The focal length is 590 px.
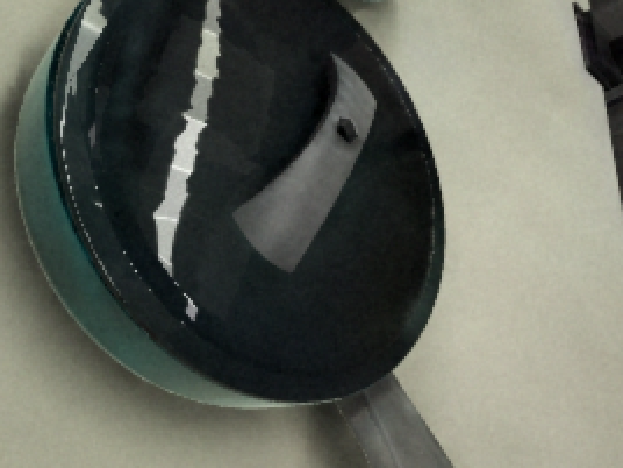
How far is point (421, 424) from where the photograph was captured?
0.15 metres

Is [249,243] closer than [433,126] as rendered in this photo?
Yes

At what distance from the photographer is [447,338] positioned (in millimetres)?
213

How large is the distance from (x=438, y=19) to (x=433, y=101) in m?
0.05

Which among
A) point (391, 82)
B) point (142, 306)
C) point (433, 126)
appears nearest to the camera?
point (142, 306)

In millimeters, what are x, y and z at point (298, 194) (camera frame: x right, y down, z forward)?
(-3, -8, 120)

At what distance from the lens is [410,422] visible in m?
0.15

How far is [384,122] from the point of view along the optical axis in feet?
0.52

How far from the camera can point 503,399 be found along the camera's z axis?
0.23m

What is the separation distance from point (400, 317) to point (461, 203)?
0.12 meters

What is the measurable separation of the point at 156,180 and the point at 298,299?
1.48 inches

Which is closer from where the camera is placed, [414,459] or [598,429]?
[414,459]

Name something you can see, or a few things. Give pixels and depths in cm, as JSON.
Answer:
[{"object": "teal frying pan", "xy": [56, 231], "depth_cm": 10.8}]

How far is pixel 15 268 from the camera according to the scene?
0.12 meters

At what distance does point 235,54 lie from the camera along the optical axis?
0.417ft

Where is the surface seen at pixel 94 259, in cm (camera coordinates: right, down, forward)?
(-3.7, 0.4, 10.1)

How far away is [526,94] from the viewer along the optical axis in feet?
1.07
